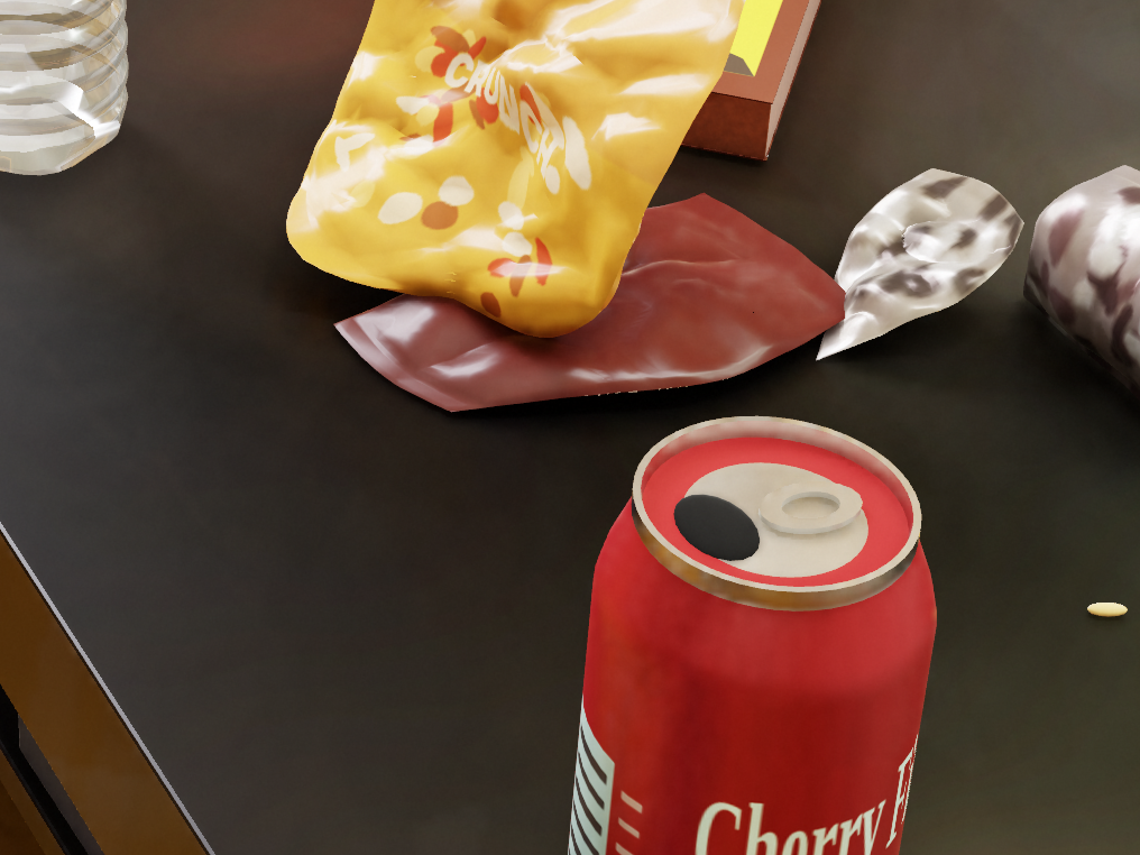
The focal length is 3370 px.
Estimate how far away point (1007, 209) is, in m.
0.91
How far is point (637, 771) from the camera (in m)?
0.64
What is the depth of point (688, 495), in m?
0.64
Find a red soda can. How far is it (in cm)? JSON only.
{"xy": [797, 605], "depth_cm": 61.3}
